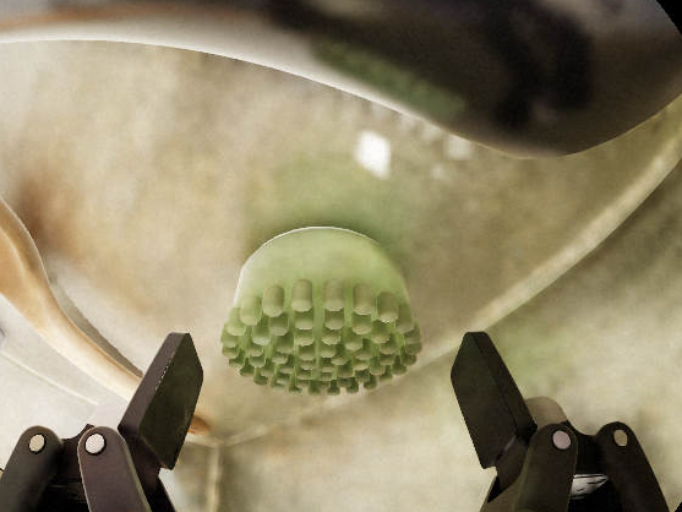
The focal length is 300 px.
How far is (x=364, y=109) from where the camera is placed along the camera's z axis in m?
0.066

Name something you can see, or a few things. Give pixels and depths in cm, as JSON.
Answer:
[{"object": "wooden spoon", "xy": [3, 265], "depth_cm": 7.0}, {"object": "green scrub brush", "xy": [354, 315], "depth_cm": 7.5}]

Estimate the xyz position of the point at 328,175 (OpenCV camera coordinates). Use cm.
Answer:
(-0.3, -2.2, 7.8)

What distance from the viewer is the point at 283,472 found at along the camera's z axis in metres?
0.184

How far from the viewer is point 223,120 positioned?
6.5 cm

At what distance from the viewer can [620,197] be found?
8.1 centimetres

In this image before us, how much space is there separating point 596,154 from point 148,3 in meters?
0.119

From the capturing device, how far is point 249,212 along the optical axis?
0.278 ft

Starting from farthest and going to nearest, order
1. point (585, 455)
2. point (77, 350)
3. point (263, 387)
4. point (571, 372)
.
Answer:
1. point (263, 387)
2. point (77, 350)
3. point (571, 372)
4. point (585, 455)

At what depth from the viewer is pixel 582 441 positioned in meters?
0.044

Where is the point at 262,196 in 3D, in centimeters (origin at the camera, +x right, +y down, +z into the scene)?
(-2.2, -1.7, 8.1)

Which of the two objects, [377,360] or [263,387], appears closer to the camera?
[377,360]

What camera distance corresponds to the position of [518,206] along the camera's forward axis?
0.086 meters

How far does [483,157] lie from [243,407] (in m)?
0.222

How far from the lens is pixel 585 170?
7.5cm

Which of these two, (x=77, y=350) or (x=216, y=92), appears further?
(x=77, y=350)

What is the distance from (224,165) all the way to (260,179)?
1.1 cm

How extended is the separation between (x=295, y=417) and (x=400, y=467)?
4.45 inches
